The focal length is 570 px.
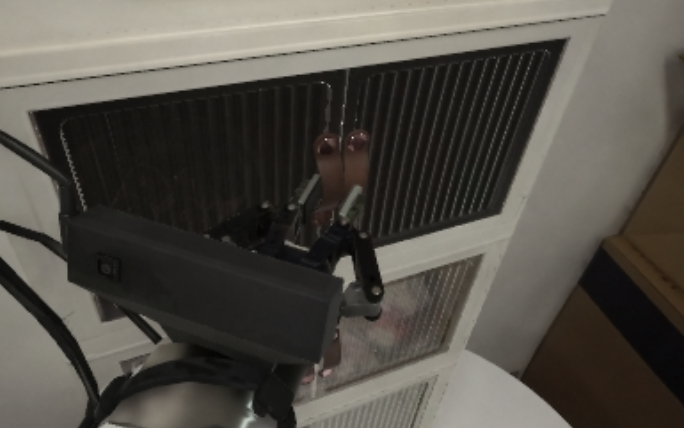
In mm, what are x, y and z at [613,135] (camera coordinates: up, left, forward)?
(161, -562, 1162)

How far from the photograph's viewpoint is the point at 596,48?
0.960 metres

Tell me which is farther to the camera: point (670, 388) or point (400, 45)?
point (670, 388)

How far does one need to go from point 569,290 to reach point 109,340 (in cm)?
140.2

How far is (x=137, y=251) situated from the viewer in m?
0.263

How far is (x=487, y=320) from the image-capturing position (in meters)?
1.526

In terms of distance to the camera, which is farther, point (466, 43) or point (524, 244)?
point (524, 244)

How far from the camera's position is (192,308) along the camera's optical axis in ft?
0.872

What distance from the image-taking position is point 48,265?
0.403 metres

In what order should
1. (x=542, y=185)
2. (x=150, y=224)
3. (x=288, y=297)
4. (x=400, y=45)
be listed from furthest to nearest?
(x=542, y=185) > (x=400, y=45) > (x=150, y=224) > (x=288, y=297)

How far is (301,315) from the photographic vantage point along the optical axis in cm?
24.8

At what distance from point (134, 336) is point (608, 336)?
1330 mm

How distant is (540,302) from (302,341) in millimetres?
1462

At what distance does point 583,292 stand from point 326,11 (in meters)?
1.368

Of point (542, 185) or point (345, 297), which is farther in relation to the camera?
point (542, 185)

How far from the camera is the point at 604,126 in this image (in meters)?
1.128

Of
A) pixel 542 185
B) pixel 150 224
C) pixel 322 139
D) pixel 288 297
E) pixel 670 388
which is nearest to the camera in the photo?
pixel 288 297

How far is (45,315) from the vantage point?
0.292m

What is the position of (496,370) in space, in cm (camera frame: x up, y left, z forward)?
(-30.8, -30.5, 112.8)

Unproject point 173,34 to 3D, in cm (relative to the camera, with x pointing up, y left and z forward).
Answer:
(10.2, 9.5, 32.5)

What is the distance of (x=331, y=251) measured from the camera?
37.8cm

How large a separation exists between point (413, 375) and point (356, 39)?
1.777ft

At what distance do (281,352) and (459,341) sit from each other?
1.837 ft
